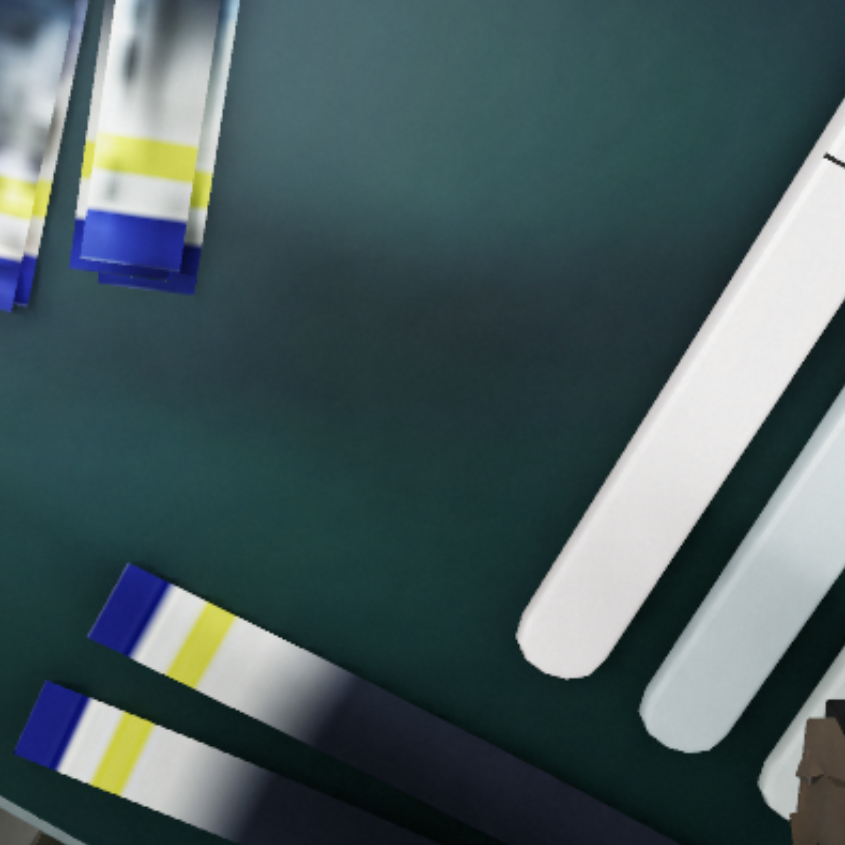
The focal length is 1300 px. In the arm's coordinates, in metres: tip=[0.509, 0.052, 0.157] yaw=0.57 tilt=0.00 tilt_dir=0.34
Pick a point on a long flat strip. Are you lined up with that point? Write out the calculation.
Long flat strip: pixel (420, 769)
Going straight down, the gripper lands at: (302, 501)
Offset right in the image ≈ 0.018 m
Offset up in the image ≈ -0.041 m
Image right, in the arm's axes = (cos(yaw), sin(yaw)) = (cos(0.57), sin(0.57)) = (0.842, 0.540)
Image up, in the arm's axes = (-sin(yaw), cos(yaw)) = (-0.540, 0.842)
Move = offset right × image right + offset up × image up = 0.018 × (0.842, 0.540) + (-0.041) × (-0.540, 0.842) = (0.037, -0.025) m
New position = tip + move = (0.509, 0.052) + (0.037, -0.025) = (0.546, 0.027) m
Length of the move = √(0.037² + (-0.025)²) = 0.045 m
Lined up (within 0.02 m)? 0.045 ≥ 0.02, so no
